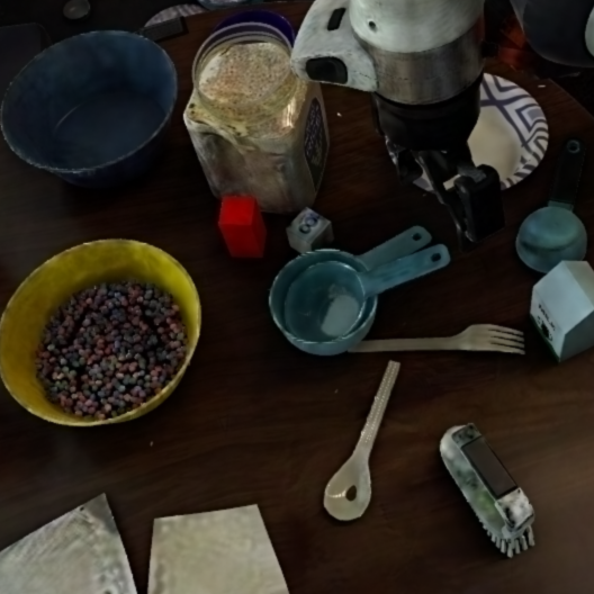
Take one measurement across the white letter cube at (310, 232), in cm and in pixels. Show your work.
Real size ≈ 4.2 cm
Opposite edges: (295, 249), (325, 218)
Apparent size = √((325 − 295)² + (249 − 218)²) = 43 px
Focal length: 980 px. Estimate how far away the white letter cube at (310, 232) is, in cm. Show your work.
Depth = focal length × real size ÷ apparent size = 980 × 4.2 ÷ 43 = 95.7 cm
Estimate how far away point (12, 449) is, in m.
0.848
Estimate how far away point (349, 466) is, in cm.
80.4
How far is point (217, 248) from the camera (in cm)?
92.0
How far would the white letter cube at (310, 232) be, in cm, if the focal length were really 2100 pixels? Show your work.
Depth = focal length × real size ÷ apparent size = 2100 × 4.2 ÷ 43 = 205.1 cm
